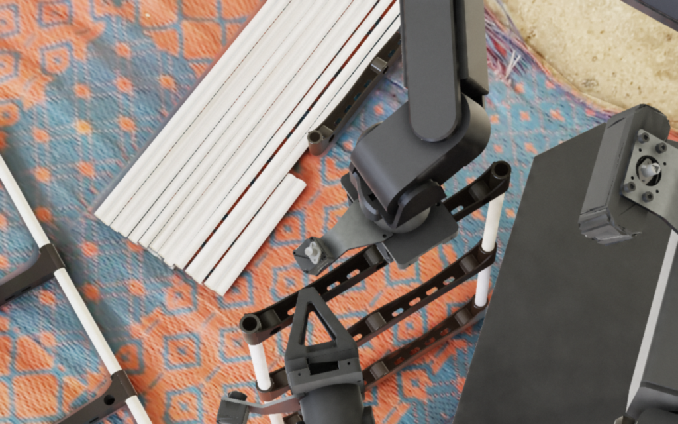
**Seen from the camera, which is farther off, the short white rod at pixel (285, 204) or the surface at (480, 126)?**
the short white rod at pixel (285, 204)

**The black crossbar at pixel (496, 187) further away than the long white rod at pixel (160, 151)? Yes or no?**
no

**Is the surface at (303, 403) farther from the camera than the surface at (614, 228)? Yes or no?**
yes

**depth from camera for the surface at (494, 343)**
1.5 m

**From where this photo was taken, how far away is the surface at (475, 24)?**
1.2 m

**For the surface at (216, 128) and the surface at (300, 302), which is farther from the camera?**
the surface at (216, 128)

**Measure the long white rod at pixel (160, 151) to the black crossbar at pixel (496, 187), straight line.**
0.6 m

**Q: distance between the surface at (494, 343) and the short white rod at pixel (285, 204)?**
0.4 m

